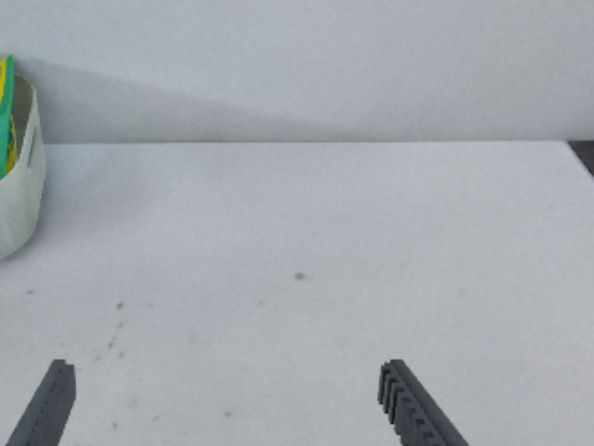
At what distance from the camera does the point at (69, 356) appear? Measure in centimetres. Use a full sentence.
In camera coordinates, the point at (69, 356) has a depth of 35.0 cm.
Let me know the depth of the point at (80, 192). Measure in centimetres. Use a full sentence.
In camera coordinates, the point at (80, 192) has a depth of 44.1 cm.
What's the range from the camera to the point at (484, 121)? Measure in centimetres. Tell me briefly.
The depth at the point at (484, 121) is 55.9 cm.
